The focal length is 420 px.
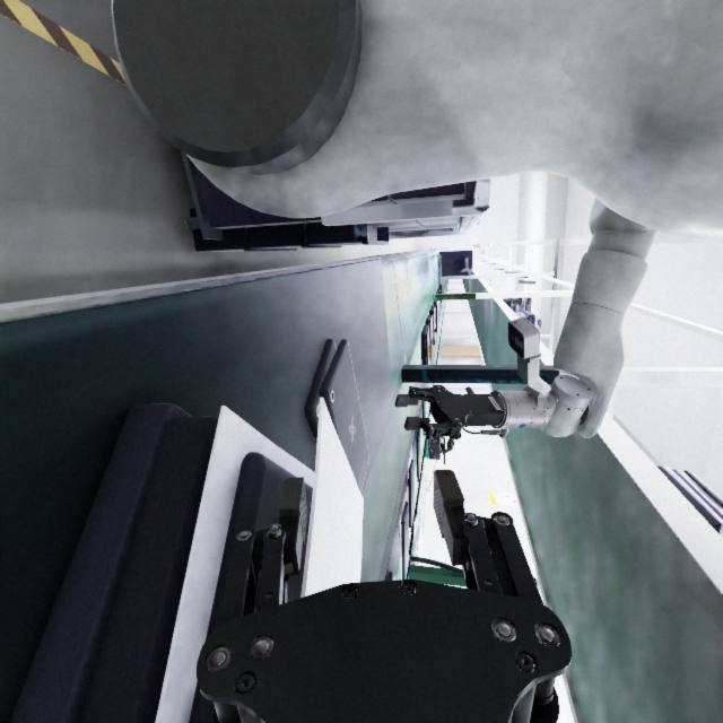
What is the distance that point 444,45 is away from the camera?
0.165 m

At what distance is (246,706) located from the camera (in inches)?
3.61

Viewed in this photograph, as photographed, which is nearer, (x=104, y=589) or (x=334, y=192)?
(x=104, y=589)

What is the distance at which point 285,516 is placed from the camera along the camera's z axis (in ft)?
0.502

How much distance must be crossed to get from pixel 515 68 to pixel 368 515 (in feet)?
2.391

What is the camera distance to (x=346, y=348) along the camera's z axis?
1.745 feet

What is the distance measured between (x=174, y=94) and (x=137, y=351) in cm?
11.7

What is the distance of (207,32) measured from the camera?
0.163 meters

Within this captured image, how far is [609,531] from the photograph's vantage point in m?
0.756

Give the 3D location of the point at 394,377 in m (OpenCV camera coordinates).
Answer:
(0.085, 0.042, 1.075)

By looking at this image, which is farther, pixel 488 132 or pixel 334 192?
pixel 334 192

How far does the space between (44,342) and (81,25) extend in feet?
4.469

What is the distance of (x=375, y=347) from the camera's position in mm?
825

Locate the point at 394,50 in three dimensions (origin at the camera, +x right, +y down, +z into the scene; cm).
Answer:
(1.3, -12.4, 16.8)

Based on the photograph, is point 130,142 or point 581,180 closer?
point 581,180

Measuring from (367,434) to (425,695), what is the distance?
63.5 cm

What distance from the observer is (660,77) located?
0.504 ft

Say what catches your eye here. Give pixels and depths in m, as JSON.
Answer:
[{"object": "small tablet", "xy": [310, 411], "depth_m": 0.430}, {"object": "white sheet", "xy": [328, 510], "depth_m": 0.194}]
